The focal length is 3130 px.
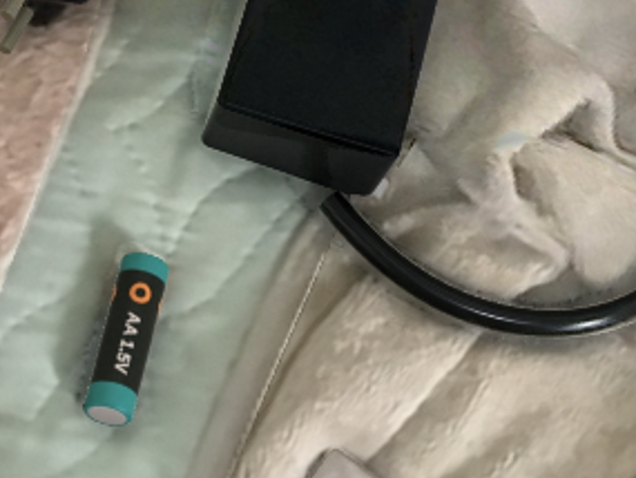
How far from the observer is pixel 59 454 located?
86.9 centimetres

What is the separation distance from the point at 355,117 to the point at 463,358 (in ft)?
0.249

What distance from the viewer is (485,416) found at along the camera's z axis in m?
0.897

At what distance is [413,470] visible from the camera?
0.885 metres

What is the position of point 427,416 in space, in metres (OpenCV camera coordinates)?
(0.031, 0.050, 0.888)

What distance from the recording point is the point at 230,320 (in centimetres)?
89.9

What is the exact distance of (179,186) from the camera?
91.2 centimetres

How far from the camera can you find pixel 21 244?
0.892 m

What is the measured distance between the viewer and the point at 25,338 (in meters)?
0.881

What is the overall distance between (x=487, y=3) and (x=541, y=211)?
0.276 ft

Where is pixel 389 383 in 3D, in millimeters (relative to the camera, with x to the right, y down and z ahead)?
(20, 41, 885)

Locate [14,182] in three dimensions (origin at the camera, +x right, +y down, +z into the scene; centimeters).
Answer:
(-8.6, -1.6, 89.4)

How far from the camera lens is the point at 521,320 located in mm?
902

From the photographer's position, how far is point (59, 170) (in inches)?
35.61

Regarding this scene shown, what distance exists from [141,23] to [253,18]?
0.044 m
